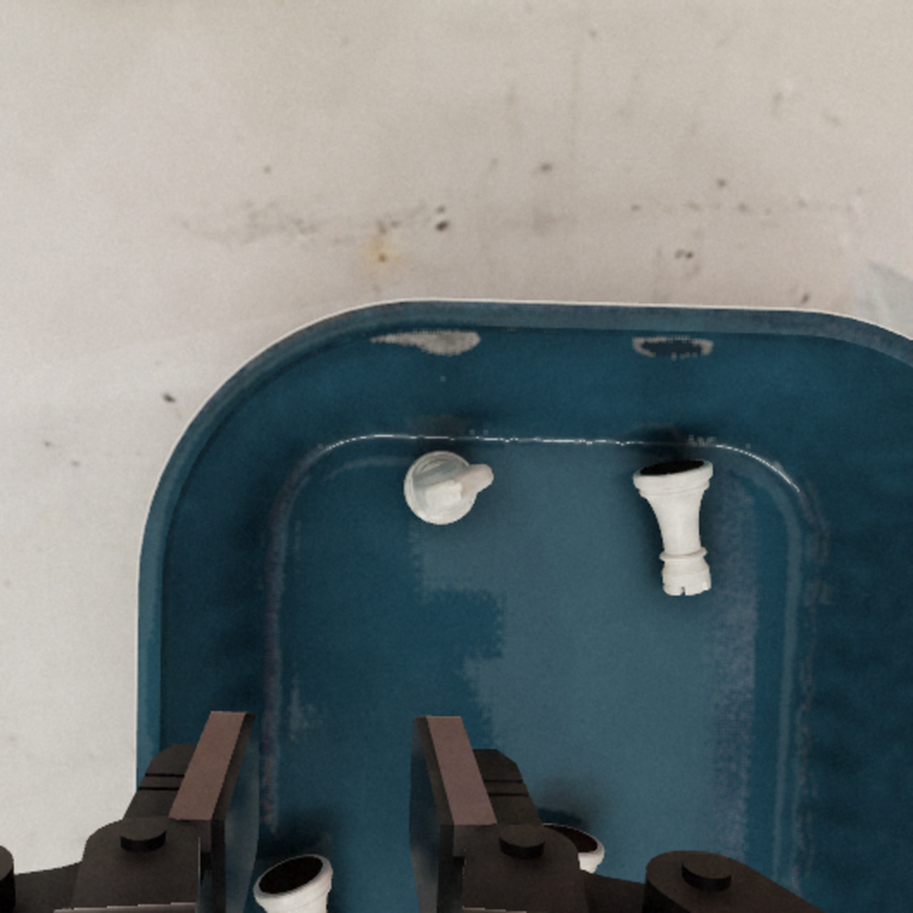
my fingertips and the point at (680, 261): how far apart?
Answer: 161 mm
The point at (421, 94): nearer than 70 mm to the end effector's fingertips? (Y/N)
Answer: N
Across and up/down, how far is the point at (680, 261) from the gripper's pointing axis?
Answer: 80 mm to the right, then 80 mm up
